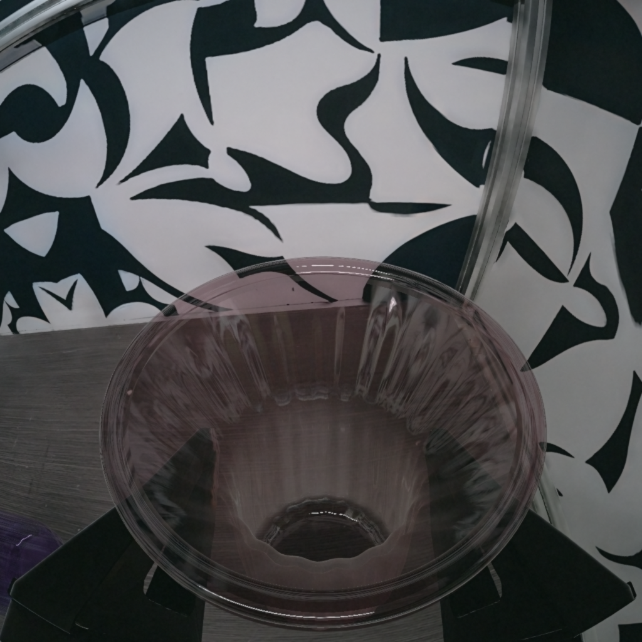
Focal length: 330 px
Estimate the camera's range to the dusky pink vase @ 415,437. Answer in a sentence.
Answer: From the viewpoint of this photo, the dusky pink vase @ 415,437 is 3.8 in away.
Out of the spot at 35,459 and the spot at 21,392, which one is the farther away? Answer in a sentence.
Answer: Between the spot at 35,459 and the spot at 21,392, the greater distance from the camera belongs to the spot at 21,392.
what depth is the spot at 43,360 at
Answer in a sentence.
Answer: Looking through the camera, the spot at 43,360 is about 13.7 in away.
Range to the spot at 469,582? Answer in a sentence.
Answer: The spot at 469,582 has a depth from the camera of 2.8 in.
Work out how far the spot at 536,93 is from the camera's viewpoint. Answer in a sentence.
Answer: The distance from the camera to the spot at 536,93 comes out to 9.2 in.
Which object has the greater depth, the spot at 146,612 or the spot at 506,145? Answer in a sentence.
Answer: Of the two, the spot at 146,612 and the spot at 506,145, the farther is the spot at 506,145.
